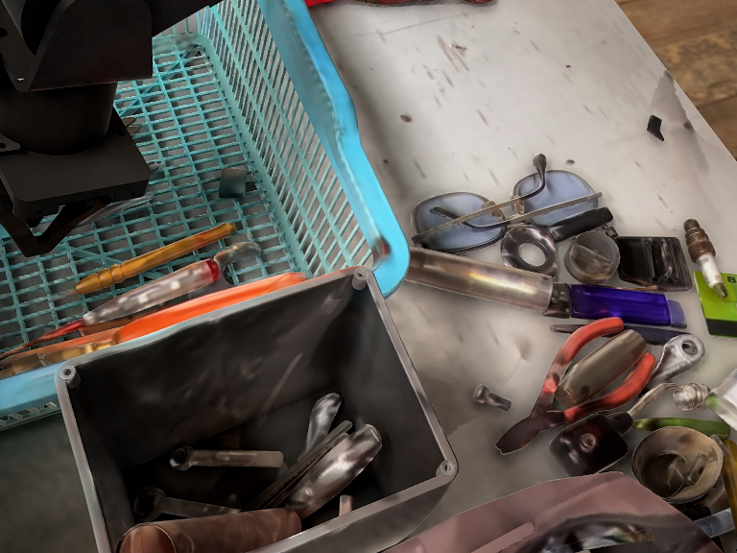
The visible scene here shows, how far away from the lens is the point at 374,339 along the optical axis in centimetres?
37.3

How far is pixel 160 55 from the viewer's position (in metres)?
0.583

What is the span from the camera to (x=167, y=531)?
287mm

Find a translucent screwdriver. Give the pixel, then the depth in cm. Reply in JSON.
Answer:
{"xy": [208, 270], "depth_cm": 48.5}

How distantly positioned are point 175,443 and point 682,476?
28.8 centimetres

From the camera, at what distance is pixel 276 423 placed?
0.461m

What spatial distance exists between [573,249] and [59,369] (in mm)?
337

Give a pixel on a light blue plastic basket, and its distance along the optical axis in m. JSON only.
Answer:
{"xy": [377, 221], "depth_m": 0.414}

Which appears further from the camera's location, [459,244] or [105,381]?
[459,244]

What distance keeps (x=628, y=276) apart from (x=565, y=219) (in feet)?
0.187

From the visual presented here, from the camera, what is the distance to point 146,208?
518 millimetres

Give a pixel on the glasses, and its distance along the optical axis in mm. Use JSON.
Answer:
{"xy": [483, 217], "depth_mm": 553}

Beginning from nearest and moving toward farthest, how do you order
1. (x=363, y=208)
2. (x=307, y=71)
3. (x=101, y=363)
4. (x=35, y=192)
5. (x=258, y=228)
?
(x=101, y=363)
(x=35, y=192)
(x=363, y=208)
(x=307, y=71)
(x=258, y=228)

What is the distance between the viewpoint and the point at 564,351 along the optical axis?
493mm

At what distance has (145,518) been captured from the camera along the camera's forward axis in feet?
1.361

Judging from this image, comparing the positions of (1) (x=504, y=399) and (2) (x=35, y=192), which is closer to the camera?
(2) (x=35, y=192)

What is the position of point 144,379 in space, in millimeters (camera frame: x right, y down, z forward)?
(-99, 46, 353)

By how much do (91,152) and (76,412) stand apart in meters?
0.134

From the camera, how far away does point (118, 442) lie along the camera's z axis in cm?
40.2

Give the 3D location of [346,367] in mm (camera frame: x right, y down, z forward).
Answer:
(-12, 50, 443)

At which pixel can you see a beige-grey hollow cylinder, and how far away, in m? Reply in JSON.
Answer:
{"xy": [662, 471], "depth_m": 0.478}
